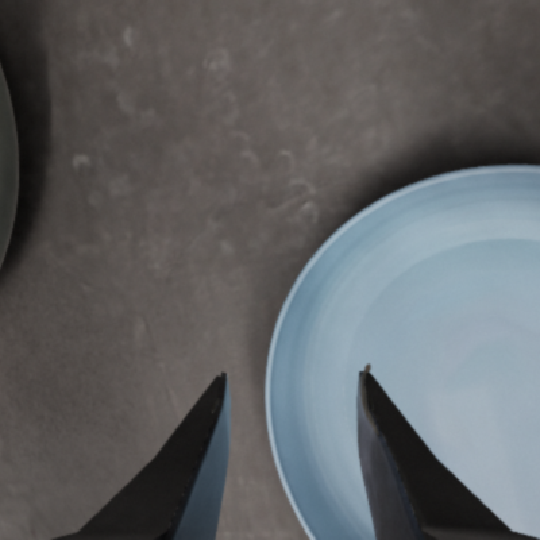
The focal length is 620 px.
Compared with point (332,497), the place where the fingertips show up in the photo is higher.
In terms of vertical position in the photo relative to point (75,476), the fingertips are further up.
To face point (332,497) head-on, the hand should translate 1.8 centimeters right and 12.3 centimeters down.
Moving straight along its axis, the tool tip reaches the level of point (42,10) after 23.2 centimeters.
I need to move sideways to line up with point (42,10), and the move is 13.4 centimeters left.
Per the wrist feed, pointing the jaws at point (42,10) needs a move up.
